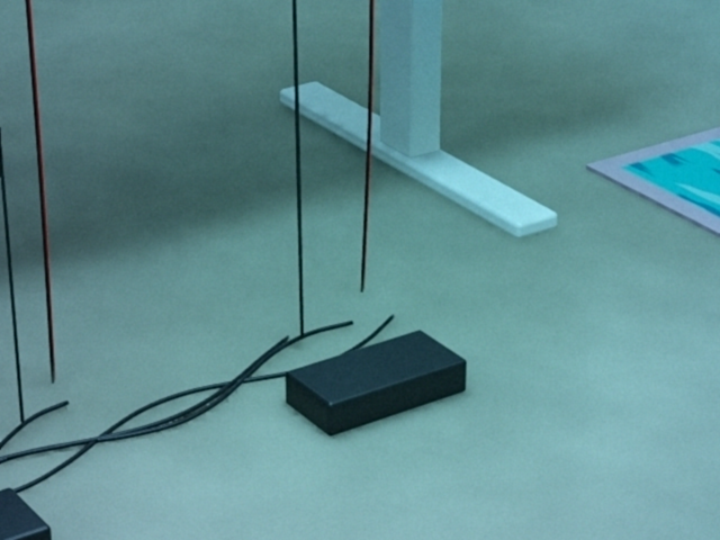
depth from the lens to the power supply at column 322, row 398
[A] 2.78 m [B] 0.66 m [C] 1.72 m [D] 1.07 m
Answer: [A] 2.78 m
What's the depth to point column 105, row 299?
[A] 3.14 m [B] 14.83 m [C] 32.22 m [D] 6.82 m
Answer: [A] 3.14 m
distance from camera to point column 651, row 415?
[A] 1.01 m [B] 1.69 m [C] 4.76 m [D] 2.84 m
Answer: [D] 2.84 m
